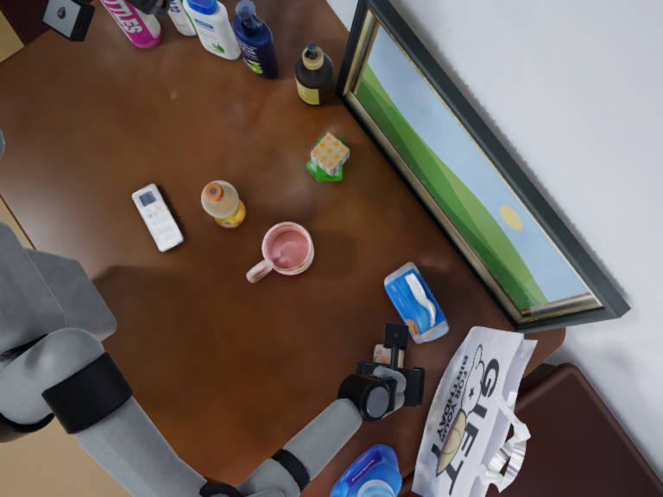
farther of the pink mug @ [294, 241] and the white gift bag @ [467, 417]: the pink mug
the surface at [51, 25] distance to camera: 64.9 centimeters
estimated depth of the blue detergent bottle @ [377, 465]: 106.4 centimeters
depth reading for the patterned cube @ [333, 154]: 118.0 centimeters
estimated 3D distance, the blue detergent bottle @ [377, 465] to the pink mug @ [294, 241]: 45.5 centimeters
